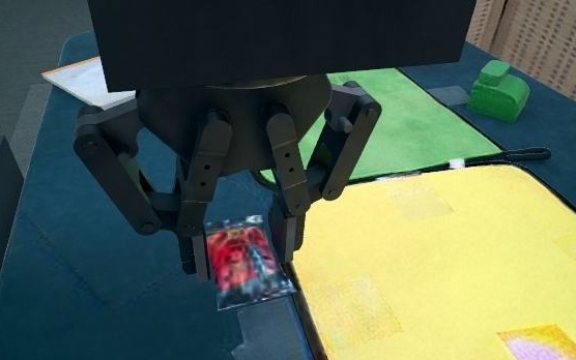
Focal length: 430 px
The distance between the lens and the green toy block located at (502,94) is 532 millimeters.
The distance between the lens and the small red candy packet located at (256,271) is 234 millimeters.
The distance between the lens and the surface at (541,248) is 363 millimeters.
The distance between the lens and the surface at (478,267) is 345 millimeters.
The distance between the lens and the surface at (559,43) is 937 millimeters.
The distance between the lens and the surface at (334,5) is 95 millimeters.
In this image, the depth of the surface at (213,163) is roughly 183 millimeters.
